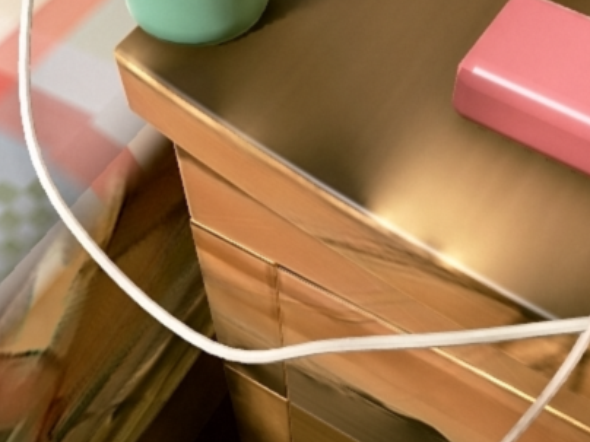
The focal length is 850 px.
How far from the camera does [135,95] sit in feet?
0.992

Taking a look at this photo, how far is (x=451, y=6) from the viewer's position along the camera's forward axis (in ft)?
0.980

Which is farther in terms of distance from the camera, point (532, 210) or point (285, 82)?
point (285, 82)

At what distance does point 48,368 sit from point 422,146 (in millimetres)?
192

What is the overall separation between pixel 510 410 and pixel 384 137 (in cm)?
13.0

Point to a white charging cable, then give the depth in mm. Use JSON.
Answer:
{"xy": [564, 326], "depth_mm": 221}

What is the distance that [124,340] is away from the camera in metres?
0.411

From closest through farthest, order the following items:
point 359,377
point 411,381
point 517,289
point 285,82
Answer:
point 517,289 < point 285,82 < point 411,381 < point 359,377

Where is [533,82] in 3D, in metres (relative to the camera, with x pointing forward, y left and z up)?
(0.244, -0.070, 0.041)

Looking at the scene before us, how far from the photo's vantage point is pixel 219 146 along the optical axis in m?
0.281

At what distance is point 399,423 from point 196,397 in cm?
19.6

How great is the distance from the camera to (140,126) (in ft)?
1.164

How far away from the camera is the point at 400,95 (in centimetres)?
27.5

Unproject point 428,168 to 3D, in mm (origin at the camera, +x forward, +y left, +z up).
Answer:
(258, -41, 16)

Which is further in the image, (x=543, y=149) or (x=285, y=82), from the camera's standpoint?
(x=285, y=82)

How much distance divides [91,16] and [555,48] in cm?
22.0

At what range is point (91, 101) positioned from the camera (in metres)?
0.355

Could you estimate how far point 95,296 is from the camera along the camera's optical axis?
36.8 cm
